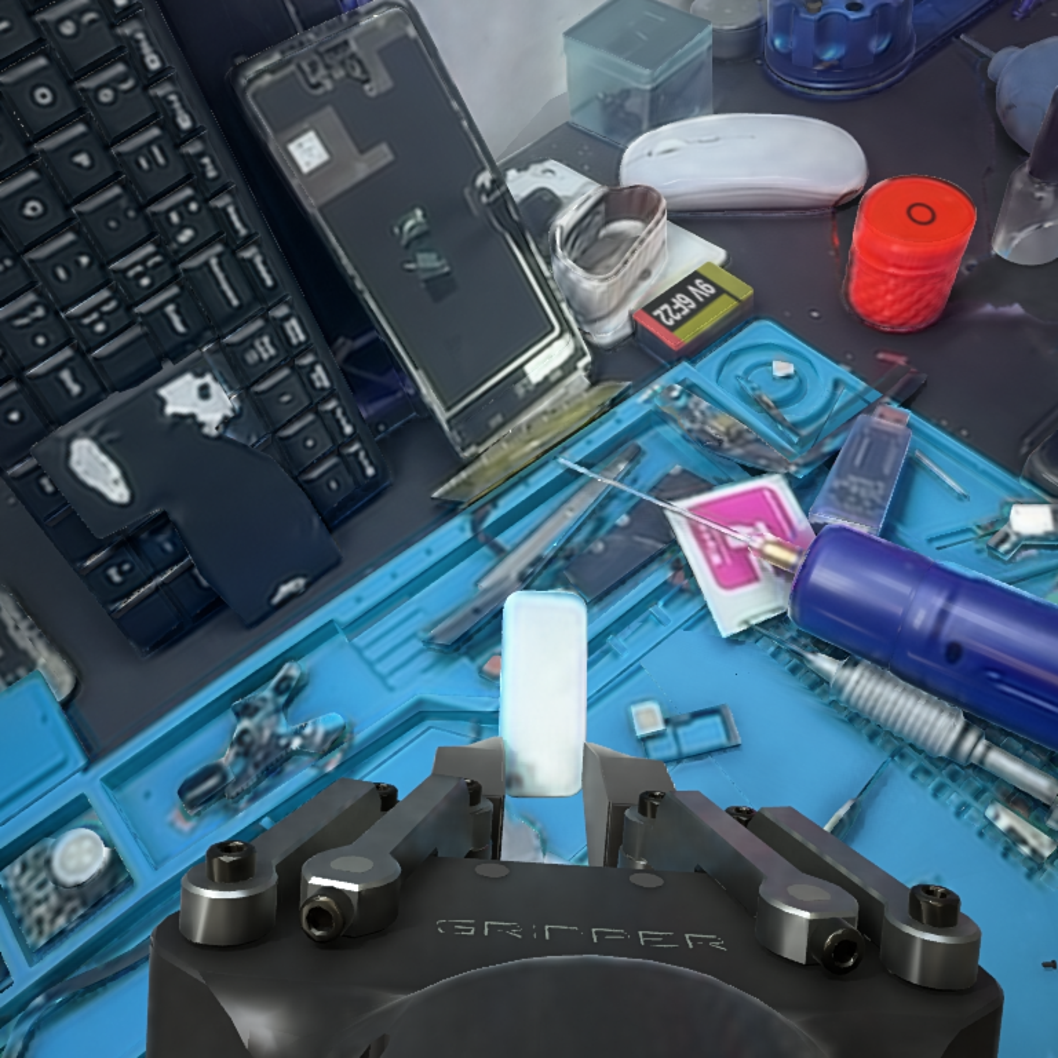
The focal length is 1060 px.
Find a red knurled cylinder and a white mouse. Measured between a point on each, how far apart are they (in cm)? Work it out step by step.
Red knurled cylinder: pixel (893, 255), depth ≈ 40.2 cm
White mouse: pixel (812, 152), depth ≈ 47.2 cm
Gap across the image ≈ 6.5 cm
Depth gap = 47.2 − 40.2 = 7.0 cm
Distance = √(gap across the image² + depth gap²) = √(6.5² + 7.0²) = 9.6 cm
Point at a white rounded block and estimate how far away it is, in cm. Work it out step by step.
Location: (559, 642)
Edge pixels: (542, 591), (542, 797)
Span in pixels = 797 − 591 = 206 px
Physical span ≈ 4.4 cm
Distance from the camera = focal length × physical span ÷ span in pixels = 1060 × 4.4 ÷ 206 = 22.6 cm
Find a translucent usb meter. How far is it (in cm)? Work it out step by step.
Location: (868, 486)
Edge pixels: (834, 462), (896, 483)
Span in pixels = √((896 − 834)² + (483 − 462)²) = 65 px
Physical span ≈ 2.2 cm
Distance from the camera = focal length × physical span ÷ span in pixels = 1060 × 2.2 ÷ 65 = 35.9 cm
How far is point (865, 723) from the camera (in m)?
0.328
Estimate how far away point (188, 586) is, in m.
0.369
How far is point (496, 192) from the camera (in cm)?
39.9
